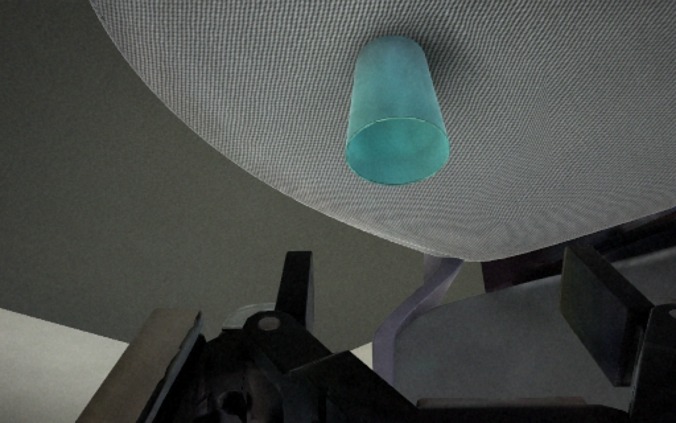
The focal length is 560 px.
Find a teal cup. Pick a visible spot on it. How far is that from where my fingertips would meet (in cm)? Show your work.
Where the fingertips would meet: pixel (432, 260), depth ≈ 17.0 cm
Teal cup: pixel (395, 82), depth ≈ 25.5 cm
Forward = object depth - fingertip depth = 25.5 - 17.0 = 8.5 cm
Right of the fingertips ≈ -0.2 cm
Down from the fingertips ≈ -7.3 cm
Total distance = sqrt(forward^2 + right^2 + down^2) = sqrt(8.5^2 + (-0.2)^2 + (-7.3)^2) = 11.2 cm
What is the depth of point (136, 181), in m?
1.146
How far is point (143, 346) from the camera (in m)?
0.102
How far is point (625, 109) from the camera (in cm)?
32.3
